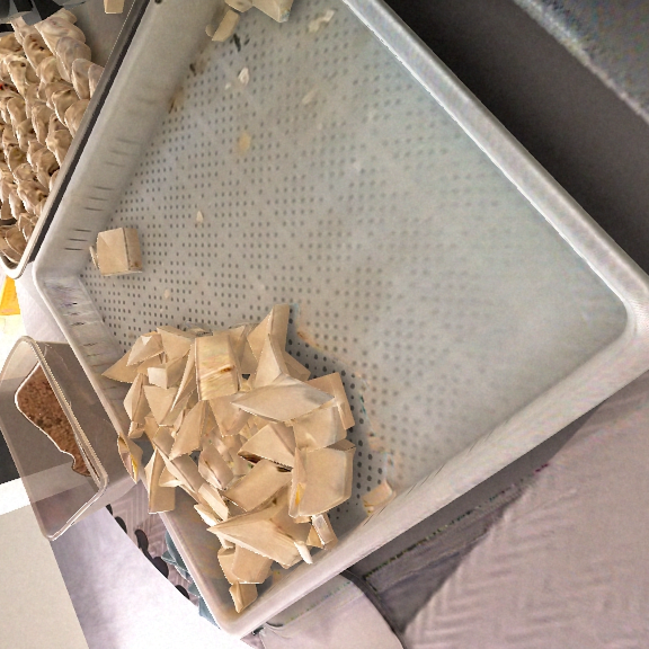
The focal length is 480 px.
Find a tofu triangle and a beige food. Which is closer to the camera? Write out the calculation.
Tofu triangle: pixel (276, 522), depth ≈ 39.6 cm
Beige food: pixel (60, 26), depth ≈ 52.1 cm
Compare the depths: 39.6 < 52.1
Answer: tofu triangle
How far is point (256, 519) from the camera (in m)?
0.40
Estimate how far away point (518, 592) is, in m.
0.34
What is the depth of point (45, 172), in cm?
56.9
